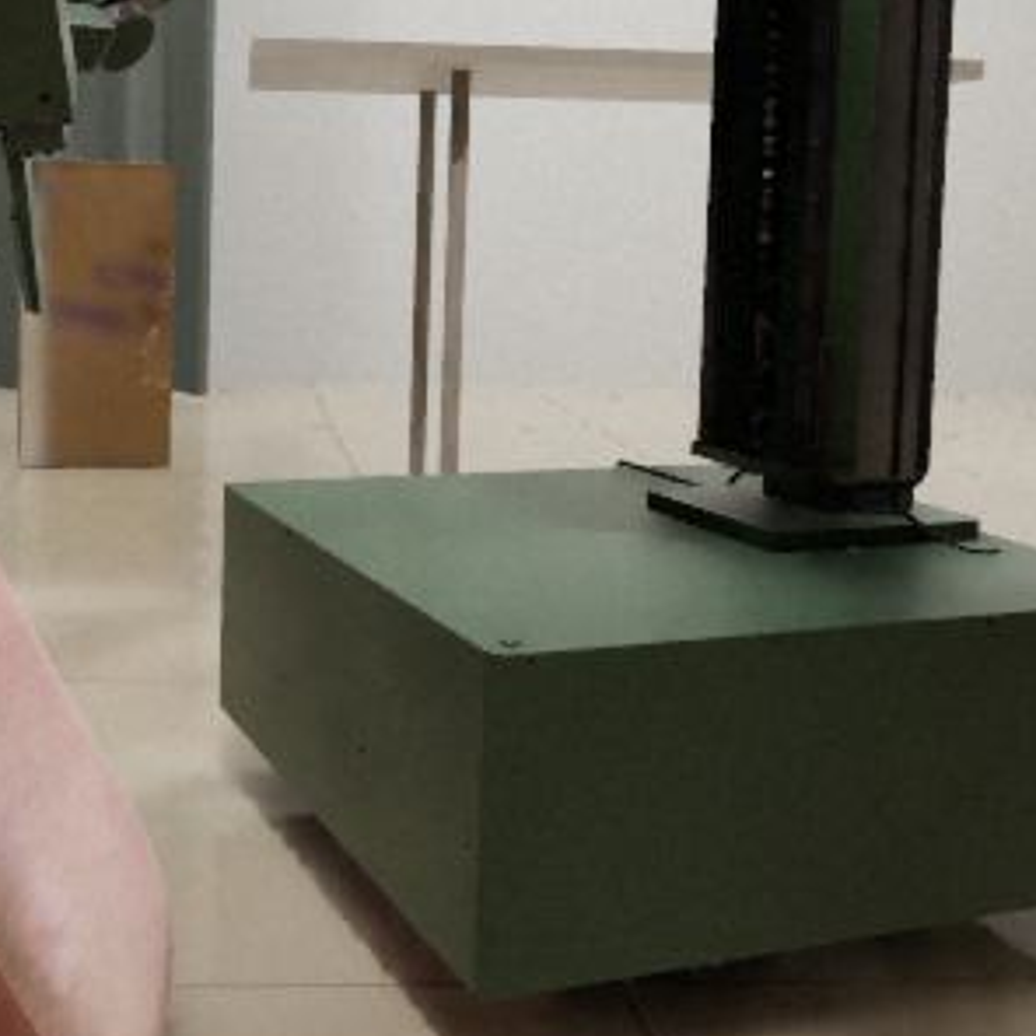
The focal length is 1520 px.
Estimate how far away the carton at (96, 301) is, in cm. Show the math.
Actual span ≈ 54.6 cm
Opposite edges: (96, 161), (96, 468)
Span in pixels = 468 - 161 = 307 px
Distance from the camera = focal length * actual span / span in pixels = 1520 * 54.6 / 307 = 270.3 cm
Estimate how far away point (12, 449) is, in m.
2.89
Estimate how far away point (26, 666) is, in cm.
82.4
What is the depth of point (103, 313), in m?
2.69
